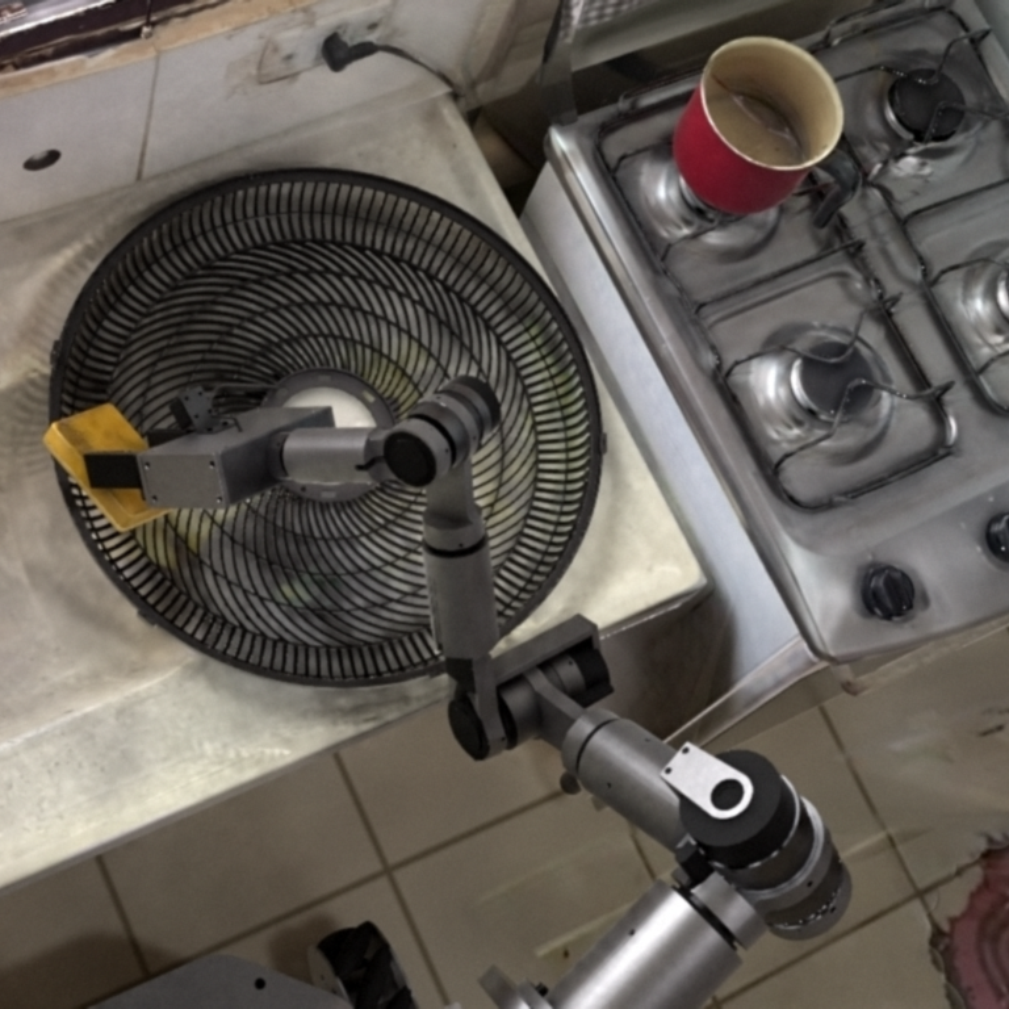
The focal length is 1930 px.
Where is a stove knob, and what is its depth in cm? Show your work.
Pixel: (880, 593)
Edge pixels: (887, 563), (887, 621)
Span in pixels = 621 − 563 = 58 px
Real span ≈ 5.3 cm
Distance = focal length × real span / span in pixels = 1930 × 5.3 / 58 = 176.4 cm
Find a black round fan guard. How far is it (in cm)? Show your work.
Pixel: (390, 418)
Edge pixels: (111, 249), (600, 480)
Span in pixels = √((600 − 111)² + (480 − 249)²) = 541 px
Real span ≈ 49.4 cm
Distance = focal length × real span / span in pixels = 1930 × 49.4 / 541 = 176.2 cm
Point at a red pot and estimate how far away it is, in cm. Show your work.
Pixel: (752, 133)
Edge pixels: (692, 95), (861, 179)
Span in pixels = √((861 − 692)² + (179 − 95)²) = 189 px
Real span ≈ 17.1 cm
Distance = focal length × real span / span in pixels = 1930 × 17.1 / 189 = 174.6 cm
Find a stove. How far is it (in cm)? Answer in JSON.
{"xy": [858, 245], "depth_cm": 185.6}
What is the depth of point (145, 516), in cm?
159.0
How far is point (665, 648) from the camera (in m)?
2.06
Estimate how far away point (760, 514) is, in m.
1.76
